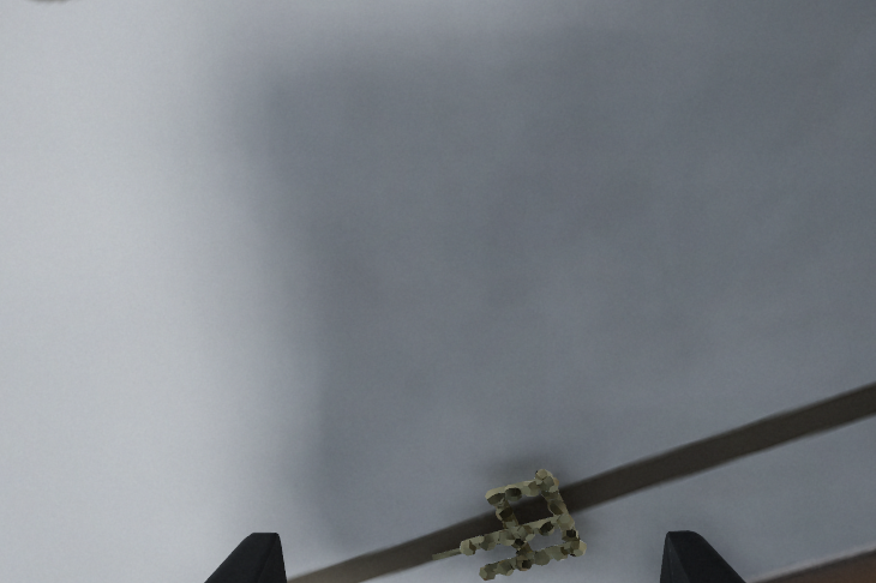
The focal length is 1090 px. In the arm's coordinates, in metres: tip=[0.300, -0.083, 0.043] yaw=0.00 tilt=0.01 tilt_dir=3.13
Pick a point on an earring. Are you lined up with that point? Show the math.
Earring: pixel (575, 545)
Where the gripper would land: (472, 466)
Offset right in the picture: about 0.012 m
Offset up in the picture: about -0.009 m
Picture right, in the arm's axes = (cos(yaw), sin(yaw)) = (cos(0.00), sin(0.00)) = (1.000, 0.000)
Picture up, in the arm's axes = (-sin(yaw), cos(yaw)) = (0.000, 1.000)
Move = offset right * picture right + offset up * picture up = 0.012 * (1.000, 0.000) + (-0.009) * (0.000, 1.000) = (0.012, -0.009) m
Goal = tip + move = (0.300, -0.083) + (0.012, -0.009) = (0.312, -0.092) m
Length of the move = sqrt(0.012^2 + (-0.009)^2) = 0.015 m
Lined up (within 0.02 m)? 0.015 < 0.02, so yes
